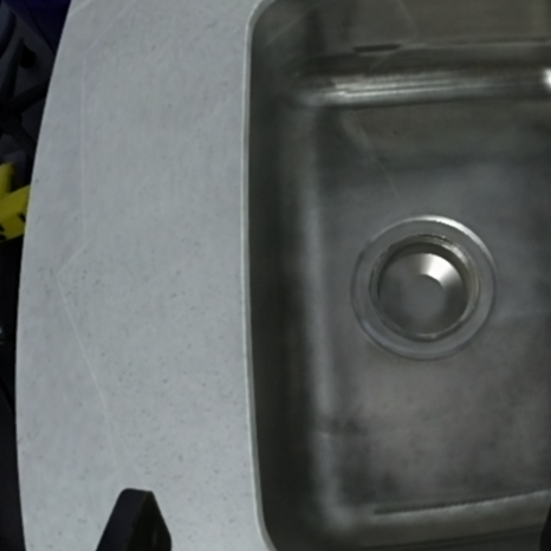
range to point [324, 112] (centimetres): 46.8
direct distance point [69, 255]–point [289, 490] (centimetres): 21.6
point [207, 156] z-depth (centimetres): 31.2
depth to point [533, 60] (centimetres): 41.8
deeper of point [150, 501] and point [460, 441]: point [460, 441]
